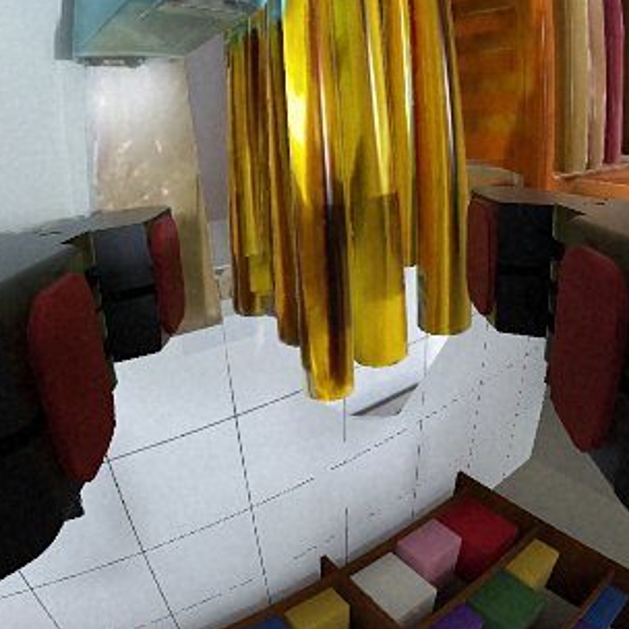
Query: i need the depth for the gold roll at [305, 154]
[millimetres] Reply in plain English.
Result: Looking through the camera, the gold roll at [305, 154] is about 158mm away.
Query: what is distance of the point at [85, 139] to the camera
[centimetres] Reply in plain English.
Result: The camera sees the point at [85, 139] at a depth of 17.1cm.
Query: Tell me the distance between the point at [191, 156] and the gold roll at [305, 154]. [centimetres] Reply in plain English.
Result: A straight line from the point at [191, 156] to the gold roll at [305, 154] would be 6.9cm long.
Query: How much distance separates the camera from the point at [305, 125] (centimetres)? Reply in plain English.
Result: From the viewpoint of this photo, the point at [305, 125] is 15.4cm away.
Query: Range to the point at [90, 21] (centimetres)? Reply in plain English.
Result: The point at [90, 21] lies at roughly 13.3cm from the camera.
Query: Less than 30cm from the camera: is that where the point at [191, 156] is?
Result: yes
